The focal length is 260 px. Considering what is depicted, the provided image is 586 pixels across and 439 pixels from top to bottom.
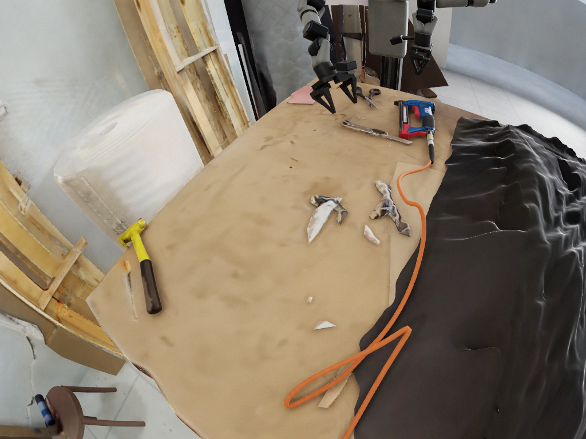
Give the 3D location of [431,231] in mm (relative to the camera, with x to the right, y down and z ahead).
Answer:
(268, 23, 448)

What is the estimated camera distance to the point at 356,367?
33.5 centimetres

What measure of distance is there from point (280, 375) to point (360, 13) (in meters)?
2.10

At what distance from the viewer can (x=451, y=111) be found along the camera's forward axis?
2.419 feet

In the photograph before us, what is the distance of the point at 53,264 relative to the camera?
718mm

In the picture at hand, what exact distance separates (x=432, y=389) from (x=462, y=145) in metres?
0.62

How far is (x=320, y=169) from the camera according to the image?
24.19 inches

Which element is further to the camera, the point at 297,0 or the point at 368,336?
the point at 297,0

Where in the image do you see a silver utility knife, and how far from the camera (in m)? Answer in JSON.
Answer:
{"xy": [354, 127], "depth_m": 0.698}

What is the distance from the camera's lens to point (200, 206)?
592mm

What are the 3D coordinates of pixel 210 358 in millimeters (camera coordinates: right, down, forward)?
(-138, 231, 372)

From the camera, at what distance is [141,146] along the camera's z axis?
541 millimetres

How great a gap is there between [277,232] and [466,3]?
95.3cm

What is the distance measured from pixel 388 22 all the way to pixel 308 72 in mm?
808

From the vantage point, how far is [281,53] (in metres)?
1.40

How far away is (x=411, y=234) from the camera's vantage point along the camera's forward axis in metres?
0.47

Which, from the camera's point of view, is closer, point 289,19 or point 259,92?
point 289,19

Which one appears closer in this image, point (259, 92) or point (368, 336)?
point (368, 336)
